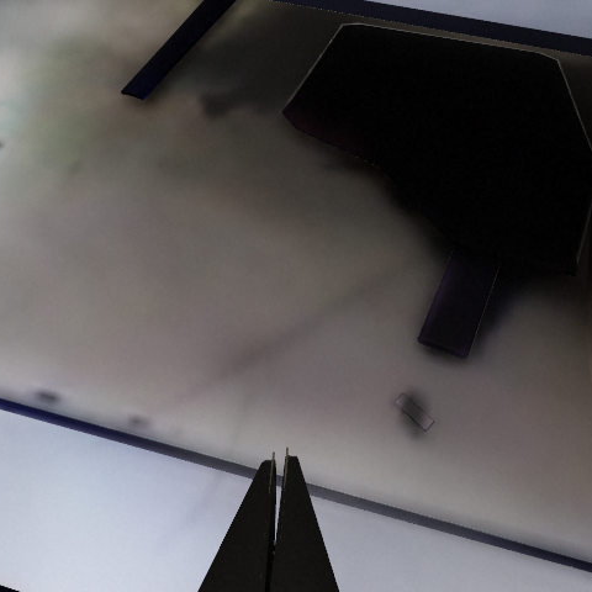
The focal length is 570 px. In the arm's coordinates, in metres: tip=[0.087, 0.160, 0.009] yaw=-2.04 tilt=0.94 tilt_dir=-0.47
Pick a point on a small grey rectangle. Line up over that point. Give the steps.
Small grey rectangle: pixel (417, 415)
Where the gripper would land: (289, 513)
Error right in the picture ≈ 0.034 m
Error up in the picture ≈ 0.024 m
Picture right, in the arm's axes = (cos(yaw), sin(yaw)) = (cos(-2.04), sin(-2.04)) = (-0.452, -0.892)
Picture up, in the arm's axes = (-sin(yaw), cos(yaw)) = (0.892, -0.452)
Move = error right × picture right + error up × picture up = 0.034 × (-0.452, -0.892) + 0.024 × (0.892, -0.452) = (0.006, -0.041) m
Target = tip + move = (0.087, 0.160) + (0.006, -0.041) = (0.093, 0.119) m
Length of the move = √(0.006² + (-0.041)²) = 0.041 m
Lined up before the move (within 0.02 m)? 0.041 ≥ 0.02, so no
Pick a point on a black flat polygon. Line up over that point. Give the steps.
Black flat polygon: pixel (438, 133)
Where the gripper would land: (289, 513)
Error right in the picture ≈ 0.048 m
Error up in the picture ≈ 0.115 m
Picture right, in the arm's axes = (cos(yaw), sin(yaw)) = (cos(-2.04), sin(-2.04)) = (-0.452, -0.892)
Picture up, in the arm's axes = (-sin(yaw), cos(yaw)) = (0.892, -0.452)
Move = error right × picture right + error up × picture up = 0.048 × (-0.452, -0.892) + 0.115 × (0.892, -0.452) = (0.081, -0.095) m
Target = tip + move = (0.087, 0.160) + (0.081, -0.095) = (0.168, 0.065) m
Length of the move = √(0.081² + (-0.095)²) = 0.125 m
Lined up before the move (within 0.02 m)? 0.125 ≥ 0.02, so no
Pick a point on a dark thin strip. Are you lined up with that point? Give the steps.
Dark thin strip: pixel (209, 17)
Where the gripper would land: (289, 513)
Error right in the picture ≈ -0.031 m
Error up in the picture ≈ 0.177 m
Picture right, in the arm's axes = (cos(yaw), sin(yaw)) = (cos(-2.04), sin(-2.04)) = (-0.452, -0.892)
Picture up, in the arm's axes = (-sin(yaw), cos(yaw)) = (0.892, -0.452)
Move = error right × picture right + error up × picture up = -0.031 × (-0.452, -0.892) + 0.177 × (0.892, -0.452) = (0.172, -0.052) m
Target = tip + move = (0.087, 0.160) + (0.172, -0.052) = (0.259, 0.108) m
Length of the move = √(0.172² + (-0.052)²) = 0.180 m
Lined up (within 0.02 m)? 0.180 ≥ 0.02, so no
